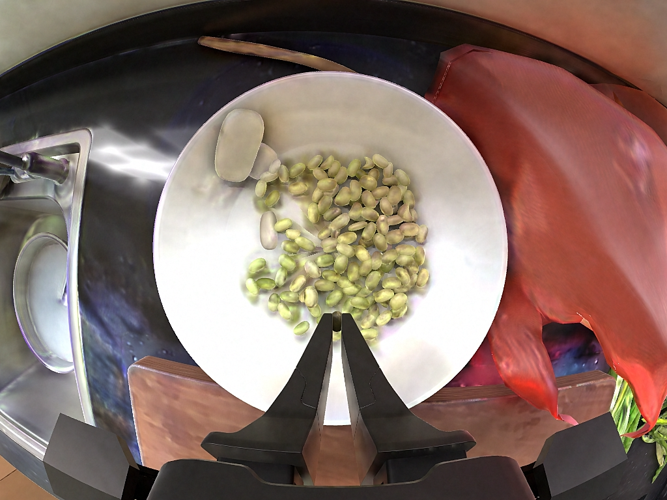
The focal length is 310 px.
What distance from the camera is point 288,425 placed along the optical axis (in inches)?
3.09

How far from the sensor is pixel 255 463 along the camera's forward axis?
73mm

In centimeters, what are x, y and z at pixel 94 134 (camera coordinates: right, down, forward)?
(-20.7, -10.0, 19.7)

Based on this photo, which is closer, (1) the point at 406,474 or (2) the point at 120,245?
(1) the point at 406,474

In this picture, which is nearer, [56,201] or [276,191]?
[276,191]

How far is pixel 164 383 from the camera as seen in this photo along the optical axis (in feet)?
0.57

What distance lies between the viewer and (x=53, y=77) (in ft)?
0.65

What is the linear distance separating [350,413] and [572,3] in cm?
27.3

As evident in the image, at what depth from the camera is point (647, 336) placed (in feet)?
0.24

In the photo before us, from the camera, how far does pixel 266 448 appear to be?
65 millimetres

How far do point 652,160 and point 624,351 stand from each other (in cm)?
9.0

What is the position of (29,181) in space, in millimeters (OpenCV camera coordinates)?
(-321, -72, 206)

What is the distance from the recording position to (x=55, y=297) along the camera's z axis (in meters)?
0.33

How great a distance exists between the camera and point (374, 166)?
18.8 centimetres

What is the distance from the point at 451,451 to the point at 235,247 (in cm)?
16.3

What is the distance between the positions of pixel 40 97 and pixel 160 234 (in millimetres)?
272

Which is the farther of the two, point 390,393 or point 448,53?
point 448,53
